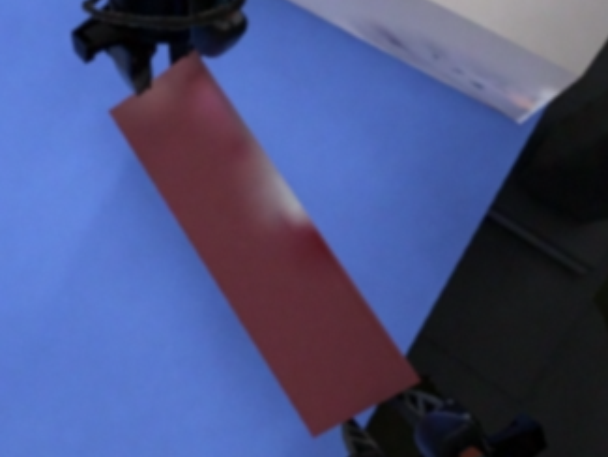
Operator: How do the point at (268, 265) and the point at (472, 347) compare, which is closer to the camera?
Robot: The point at (268, 265).
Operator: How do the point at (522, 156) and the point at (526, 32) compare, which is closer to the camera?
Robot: The point at (526, 32).
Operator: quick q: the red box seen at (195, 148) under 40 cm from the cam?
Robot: No.
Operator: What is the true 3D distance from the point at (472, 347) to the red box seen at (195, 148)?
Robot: 84.4 cm.
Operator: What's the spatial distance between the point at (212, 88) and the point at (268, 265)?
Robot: 14.5 cm.
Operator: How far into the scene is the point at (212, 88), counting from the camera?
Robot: 63.3 cm.
